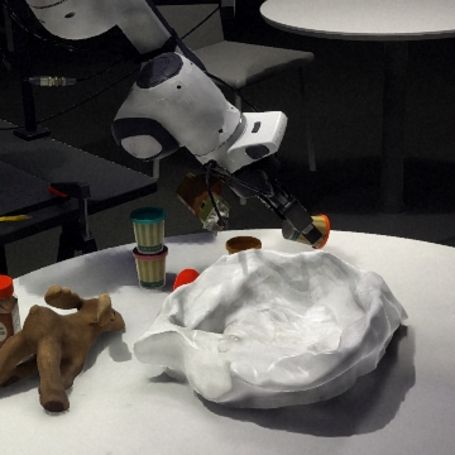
Between the brown toy moose at pixel (65, 348) and the striped tub at pixel (290, 231), the one closer to the camera is the brown toy moose.
In reality, the white crumpled container at pixel (216, 329) is 0.25m wide.
